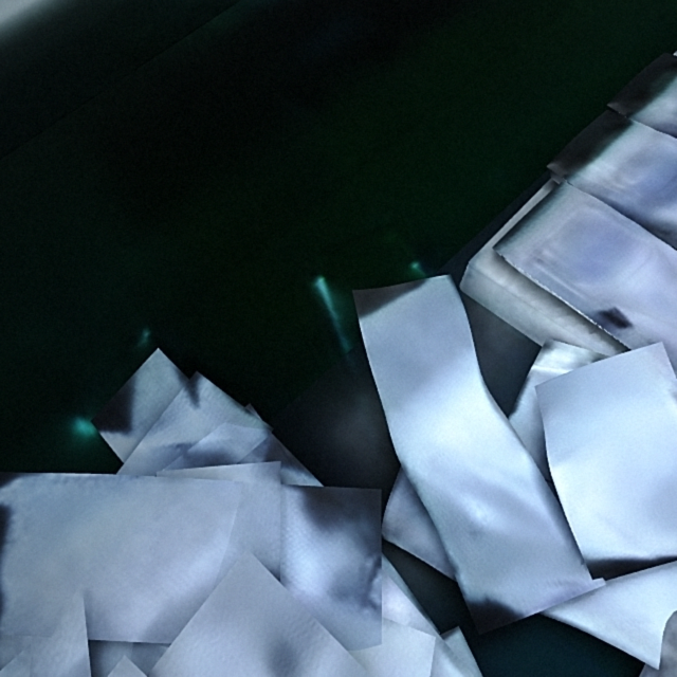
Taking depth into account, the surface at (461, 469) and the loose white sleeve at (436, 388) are 4.3 cm apart.
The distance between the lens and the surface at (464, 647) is 17.6 cm.
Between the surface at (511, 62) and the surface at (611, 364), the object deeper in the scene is the surface at (511, 62).
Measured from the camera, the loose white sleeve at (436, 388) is 21.5 cm away.
